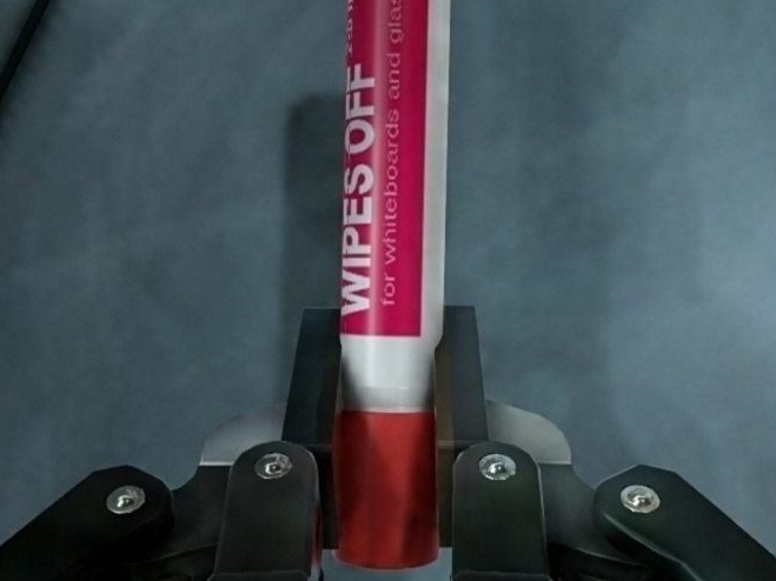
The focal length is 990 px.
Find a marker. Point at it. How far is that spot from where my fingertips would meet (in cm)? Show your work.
Where the fingertips would meet: pixel (390, 352), depth: about 17.9 cm
Marker: pixel (383, 5), depth: about 15.7 cm
Ahead = object depth - fingertip depth = 15.7 - 17.9 = -2.2 cm
Right of the fingertips: about -0.1 cm
Down from the fingertips: about -5.6 cm
Straight-line distance = sqrt(ahead^2 + right^2 + down^2) = sqrt((-2.2)^2 + (-0.1)^2 + (-5.6)^2) = 6.0 cm
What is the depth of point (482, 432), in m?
0.144
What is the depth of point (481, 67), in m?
0.227
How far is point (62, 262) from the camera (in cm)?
23.4
